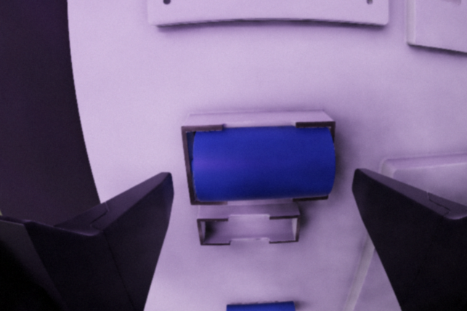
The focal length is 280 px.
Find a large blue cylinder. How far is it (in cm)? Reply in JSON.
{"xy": [309, 158], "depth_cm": 10.9}
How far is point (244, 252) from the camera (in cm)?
16.5
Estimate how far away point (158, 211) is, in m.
0.09
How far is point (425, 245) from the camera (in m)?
0.06
